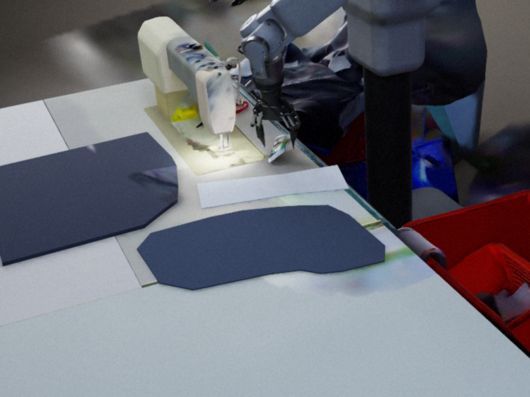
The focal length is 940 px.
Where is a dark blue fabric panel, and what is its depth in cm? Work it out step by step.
Pixel: (329, 229)
Endpoints: (143, 259), (368, 231)
Apparent size = sqrt((368 - 143)^2 + (259 - 231)^2) = 227 px
Real size ≈ 45.7 cm
Distance = focal length * real size / apparent size = 940 * 45.7 / 227 = 189.2 cm
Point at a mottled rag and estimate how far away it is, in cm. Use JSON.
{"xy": [281, 147], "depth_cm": 223.3}
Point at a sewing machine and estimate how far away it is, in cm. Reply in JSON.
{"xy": [189, 67], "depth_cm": 224.3}
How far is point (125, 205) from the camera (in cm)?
207.5
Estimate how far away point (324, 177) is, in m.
2.139
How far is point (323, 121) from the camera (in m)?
2.848
